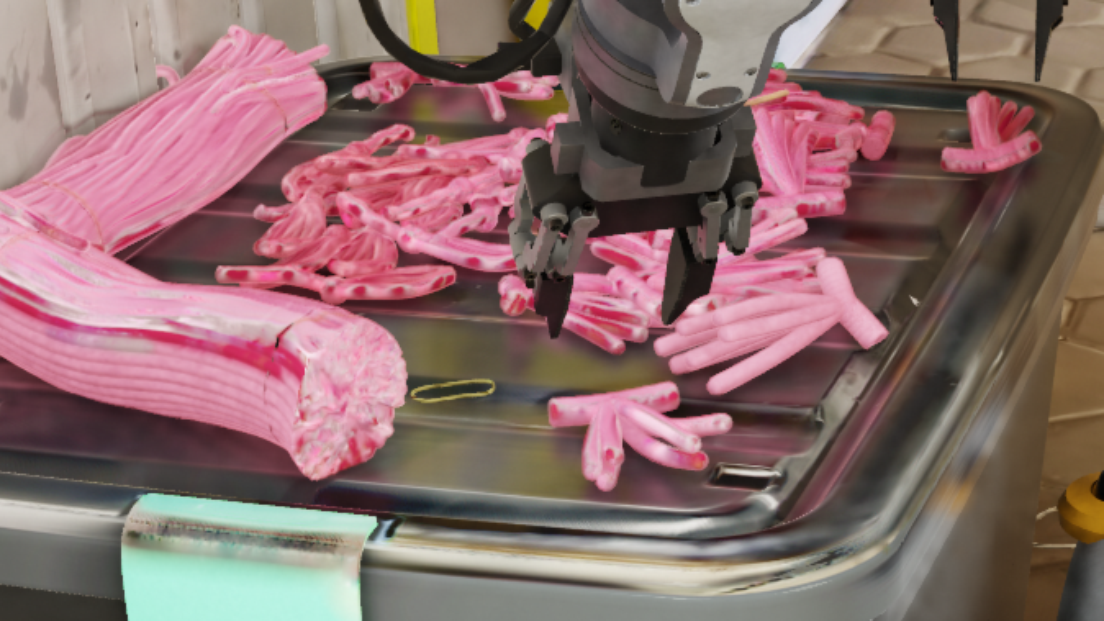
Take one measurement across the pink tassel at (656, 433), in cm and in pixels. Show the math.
Physical size ≈ 6.4 cm
Edge pixels: (583, 444), (732, 422)
Size in the image = √((732 - 583)² + (444 - 422)²) = 151 px
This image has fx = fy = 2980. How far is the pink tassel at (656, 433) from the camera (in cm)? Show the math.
Distance = focal length × physical size / size in the image = 2980 × 6.4 / 151 = 126.3 cm
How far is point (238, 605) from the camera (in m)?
1.201
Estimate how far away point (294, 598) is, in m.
1.190
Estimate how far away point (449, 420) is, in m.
1.312
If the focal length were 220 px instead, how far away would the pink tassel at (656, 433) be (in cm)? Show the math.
Distance = focal length × physical size / size in the image = 220 × 6.4 / 151 = 9.3 cm
